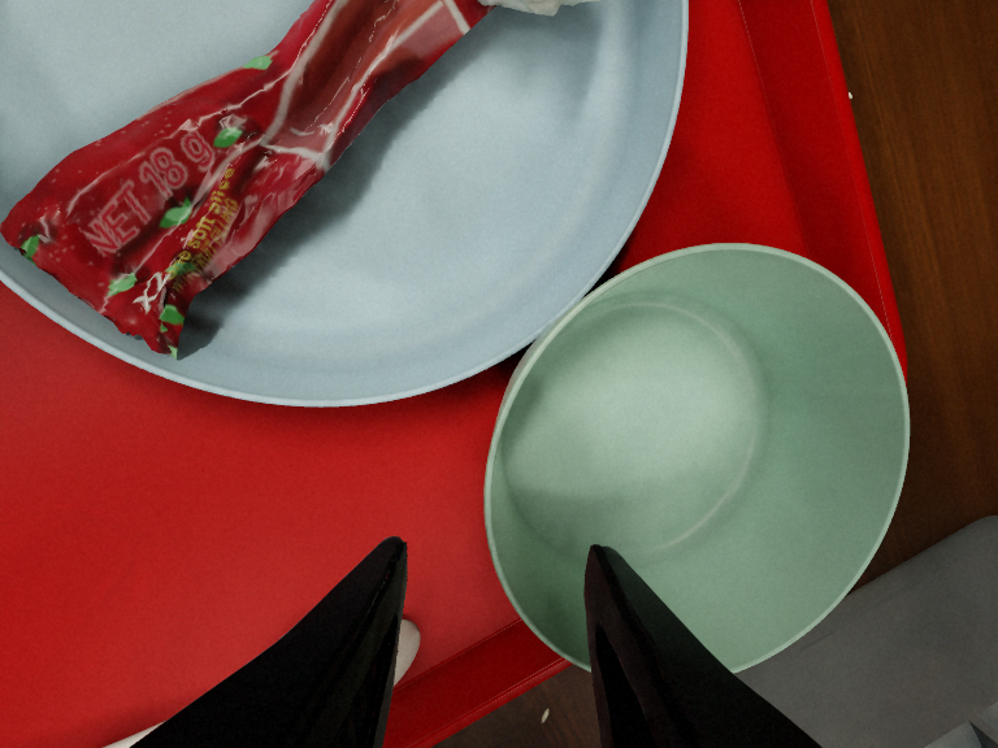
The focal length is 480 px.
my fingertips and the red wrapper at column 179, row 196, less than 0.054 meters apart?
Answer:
No
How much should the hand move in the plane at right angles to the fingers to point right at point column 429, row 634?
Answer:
0.025 meters left, then 0.082 meters down
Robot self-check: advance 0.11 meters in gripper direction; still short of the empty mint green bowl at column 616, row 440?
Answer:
No
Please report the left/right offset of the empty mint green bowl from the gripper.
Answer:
0.040 meters right
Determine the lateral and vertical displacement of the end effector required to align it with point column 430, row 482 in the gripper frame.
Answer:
0.023 meters left, then 0.026 meters down
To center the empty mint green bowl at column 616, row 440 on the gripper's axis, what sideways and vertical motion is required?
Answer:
0.040 meters right, then 0.018 meters down
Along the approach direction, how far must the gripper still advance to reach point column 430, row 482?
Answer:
Approximately 0.062 meters
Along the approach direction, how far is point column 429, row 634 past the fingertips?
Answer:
Approximately 0.048 meters
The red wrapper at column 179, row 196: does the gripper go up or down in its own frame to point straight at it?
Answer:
Up
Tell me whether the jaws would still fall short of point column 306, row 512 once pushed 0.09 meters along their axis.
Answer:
No
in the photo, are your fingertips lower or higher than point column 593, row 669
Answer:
Higher
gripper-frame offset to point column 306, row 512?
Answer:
0.062 meters left, then 0.031 meters down, then 0.053 meters forward
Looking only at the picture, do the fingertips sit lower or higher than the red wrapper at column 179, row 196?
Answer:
Lower
